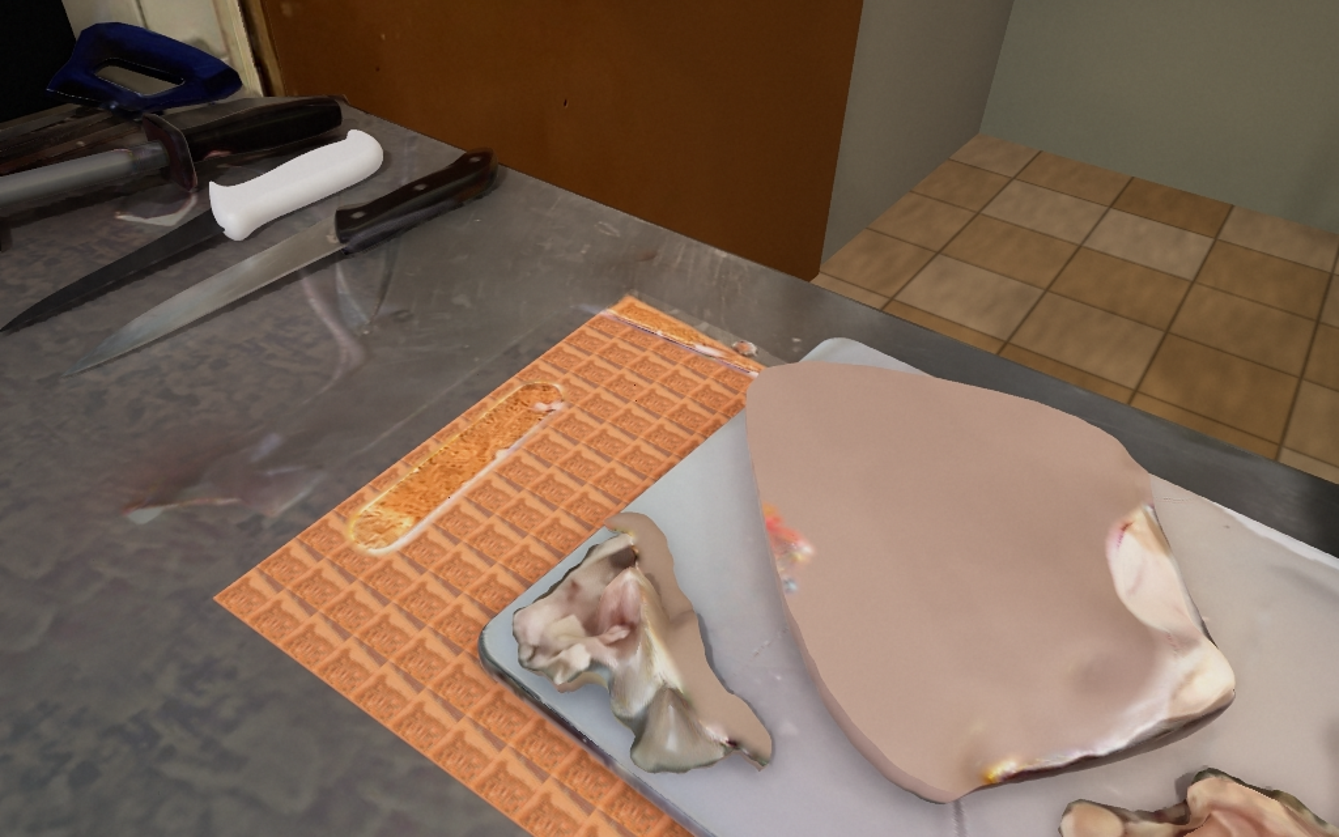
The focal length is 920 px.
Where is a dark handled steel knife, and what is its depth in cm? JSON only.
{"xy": [190, 306], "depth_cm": 55.0}
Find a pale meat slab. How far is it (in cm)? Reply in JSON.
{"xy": [1071, 631], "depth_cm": 35.5}
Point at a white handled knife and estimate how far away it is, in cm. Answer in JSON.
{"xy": [349, 162], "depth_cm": 67.7}
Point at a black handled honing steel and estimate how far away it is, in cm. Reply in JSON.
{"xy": [173, 156], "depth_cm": 65.5}
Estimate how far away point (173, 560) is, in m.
0.409
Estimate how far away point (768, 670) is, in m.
0.365
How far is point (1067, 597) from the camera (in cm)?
36.9
